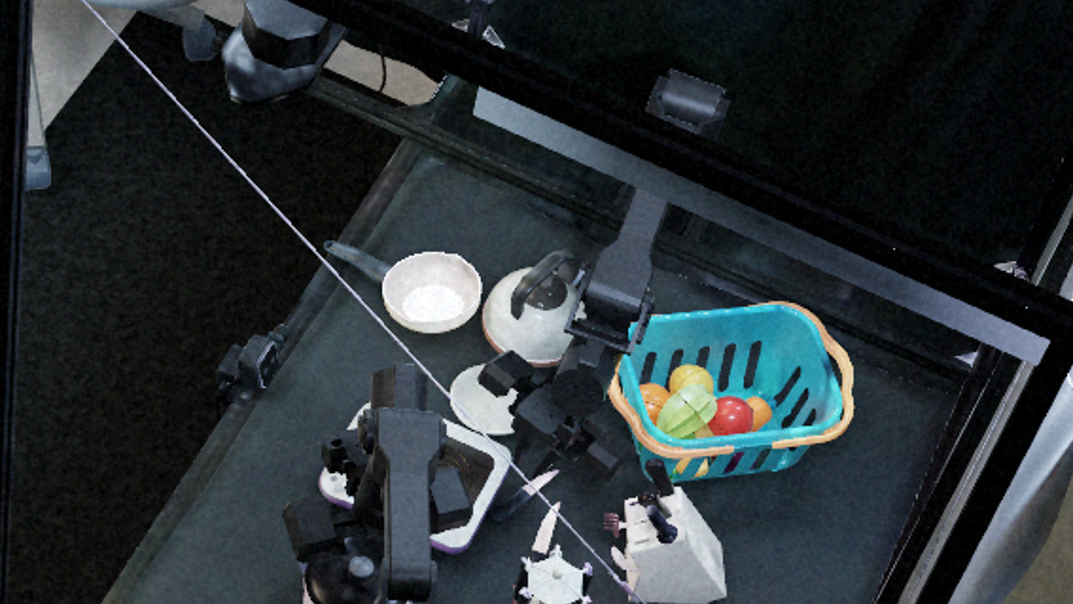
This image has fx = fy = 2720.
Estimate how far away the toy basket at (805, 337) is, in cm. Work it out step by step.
Real size ≈ 28.7 cm
Edges: (613, 404), (853, 377)
Size in pixels = √((853 - 613)² + (404 - 377)²) = 242 px
Distance from the camera = focal length · real size / size in pixels = 2720 · 28.7 / 242 = 322.6 cm
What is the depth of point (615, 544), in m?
3.05
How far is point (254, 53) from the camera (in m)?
3.31
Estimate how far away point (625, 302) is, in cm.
285.8
